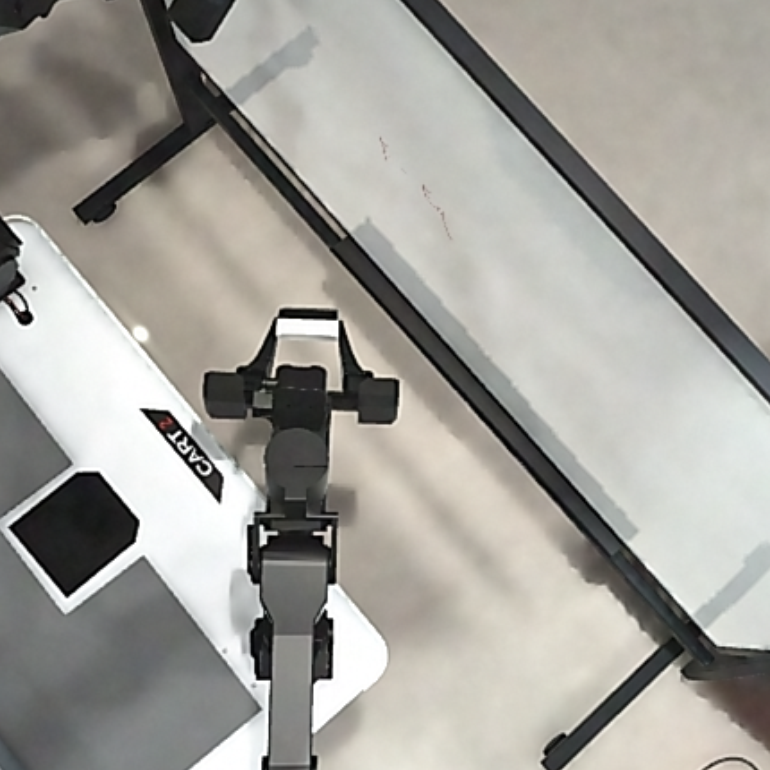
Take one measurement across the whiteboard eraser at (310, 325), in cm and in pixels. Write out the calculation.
Real span ≈ 5.8 cm
Edge pixels: (277, 325), (337, 325)
Span in the image = 337 - 277 = 60 px
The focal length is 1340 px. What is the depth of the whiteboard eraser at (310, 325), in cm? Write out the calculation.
Distance = focal length × real span / span in the image = 1340 × 5.8 / 60 = 129.5 cm
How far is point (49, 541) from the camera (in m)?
1.524
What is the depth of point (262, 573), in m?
1.199
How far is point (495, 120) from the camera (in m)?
1.102
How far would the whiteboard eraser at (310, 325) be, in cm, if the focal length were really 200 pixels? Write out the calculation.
Distance = focal length × real span / span in the image = 200 × 5.8 / 60 = 19.3 cm
